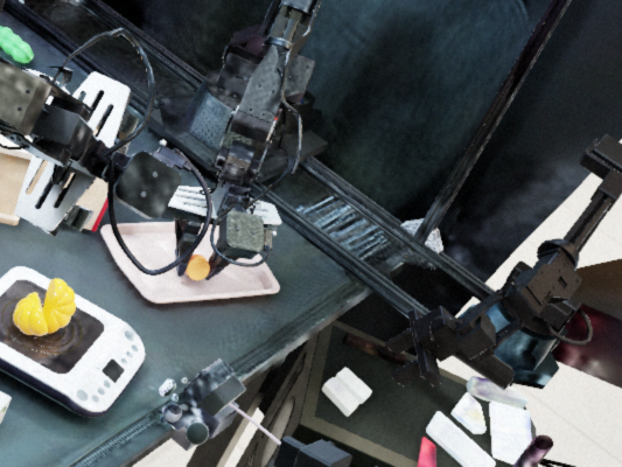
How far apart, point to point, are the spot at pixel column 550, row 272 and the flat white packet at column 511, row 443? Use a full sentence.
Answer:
Between the spot at pixel column 550, row 272 and the flat white packet at column 511, row 443, the distance is 2.0 feet.
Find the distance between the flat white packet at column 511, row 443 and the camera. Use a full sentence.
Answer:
The range from the camera to the flat white packet at column 511, row 443 is 6.2 feet.
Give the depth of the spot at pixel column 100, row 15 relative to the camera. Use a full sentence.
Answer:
The distance between the camera and the spot at pixel column 100, row 15 comes out to 6.7 feet.
